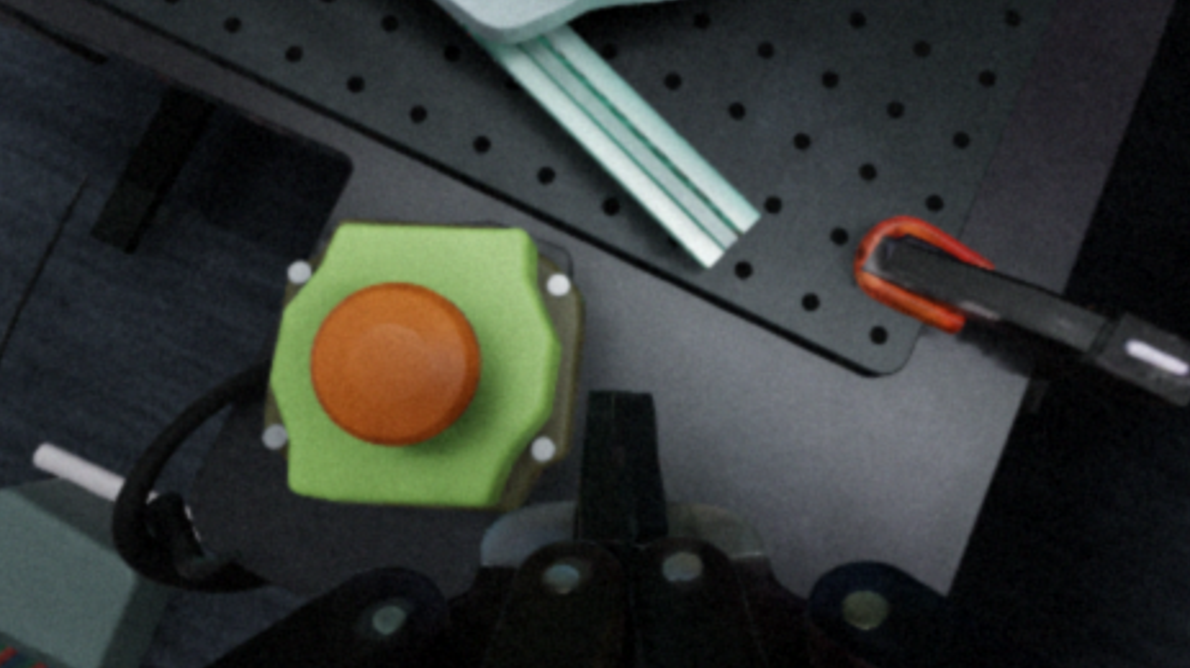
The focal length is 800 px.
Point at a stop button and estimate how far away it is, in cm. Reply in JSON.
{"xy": [445, 340], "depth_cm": 19.6}
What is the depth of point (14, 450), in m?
1.090
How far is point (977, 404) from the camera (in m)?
0.281
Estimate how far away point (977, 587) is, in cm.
107.0
